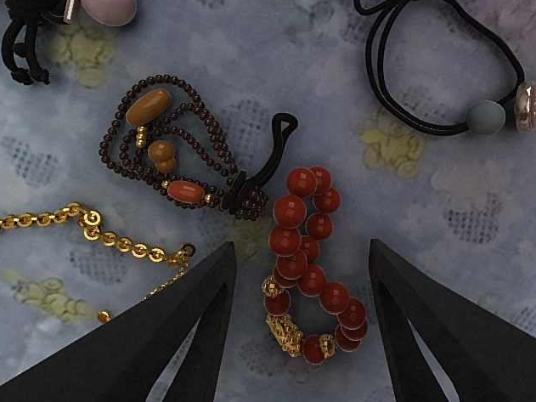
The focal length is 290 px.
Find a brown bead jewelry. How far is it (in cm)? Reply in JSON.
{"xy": [243, 204], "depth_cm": 10.2}
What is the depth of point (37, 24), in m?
0.096
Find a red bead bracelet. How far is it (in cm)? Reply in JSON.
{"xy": [286, 238], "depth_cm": 9.1}
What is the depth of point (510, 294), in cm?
12.5
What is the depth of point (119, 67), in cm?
10.6
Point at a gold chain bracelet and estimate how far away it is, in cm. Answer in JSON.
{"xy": [155, 253], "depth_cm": 11.8}
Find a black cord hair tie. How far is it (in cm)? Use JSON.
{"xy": [527, 94], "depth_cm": 9.6}
